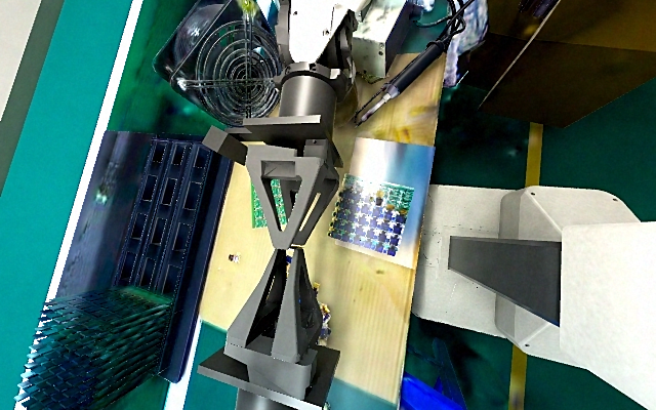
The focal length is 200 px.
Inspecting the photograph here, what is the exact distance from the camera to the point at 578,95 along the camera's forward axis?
72.6cm

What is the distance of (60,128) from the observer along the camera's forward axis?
0.59 metres

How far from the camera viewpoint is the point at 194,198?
0.40 meters

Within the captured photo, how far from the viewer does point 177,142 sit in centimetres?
41.0

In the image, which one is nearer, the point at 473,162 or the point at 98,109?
the point at 98,109

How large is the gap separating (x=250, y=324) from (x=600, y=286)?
359 millimetres

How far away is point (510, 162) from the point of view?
3.022 ft

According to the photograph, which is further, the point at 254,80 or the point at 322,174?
the point at 254,80

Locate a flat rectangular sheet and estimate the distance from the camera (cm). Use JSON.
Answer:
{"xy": [411, 174], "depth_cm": 31.4}

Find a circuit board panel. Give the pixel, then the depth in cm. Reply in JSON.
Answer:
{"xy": [396, 235], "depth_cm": 30.5}

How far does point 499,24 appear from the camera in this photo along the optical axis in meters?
0.75

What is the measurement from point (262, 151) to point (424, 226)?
0.74m

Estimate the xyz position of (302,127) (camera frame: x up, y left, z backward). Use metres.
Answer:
(0.060, 0.019, -0.152)

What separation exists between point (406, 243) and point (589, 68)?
937mm

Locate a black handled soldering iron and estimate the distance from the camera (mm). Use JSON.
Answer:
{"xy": [434, 48], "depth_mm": 310}

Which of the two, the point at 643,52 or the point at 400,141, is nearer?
the point at 400,141

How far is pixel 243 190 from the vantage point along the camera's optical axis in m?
0.39

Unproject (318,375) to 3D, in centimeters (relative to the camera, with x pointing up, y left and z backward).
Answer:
(-13.6, 0.8, -15.6)

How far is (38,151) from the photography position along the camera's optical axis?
0.60 m

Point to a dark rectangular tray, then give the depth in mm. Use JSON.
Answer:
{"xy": [187, 197], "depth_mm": 387}

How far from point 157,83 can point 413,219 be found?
69.2 cm
